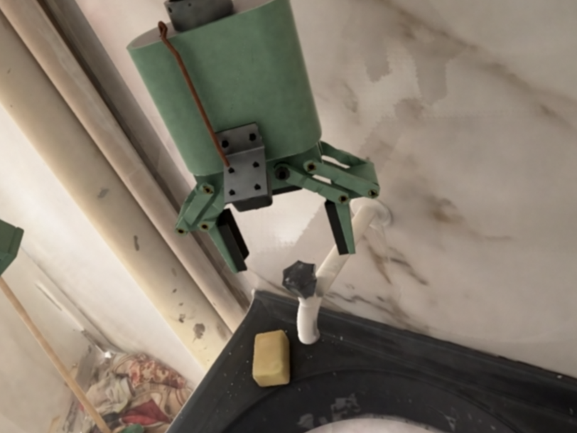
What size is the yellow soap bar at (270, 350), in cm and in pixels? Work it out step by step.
Actual size: about 7.4 cm
Endpoints: (270, 332), (271, 385)
Size in the image = sqrt((271 - 270)^2 + (385 - 332)^2) = 53 px
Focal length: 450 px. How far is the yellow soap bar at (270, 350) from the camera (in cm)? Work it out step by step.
Depth = focal length * actual size / size in the image = 450 * 7.4 / 53 = 62.8 cm
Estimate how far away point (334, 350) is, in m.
0.64
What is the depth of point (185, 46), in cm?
25.2
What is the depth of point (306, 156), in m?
0.29
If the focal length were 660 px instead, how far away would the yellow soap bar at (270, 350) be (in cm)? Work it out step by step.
Depth = focal length * actual size / size in the image = 660 * 7.4 / 53 = 92.2 cm
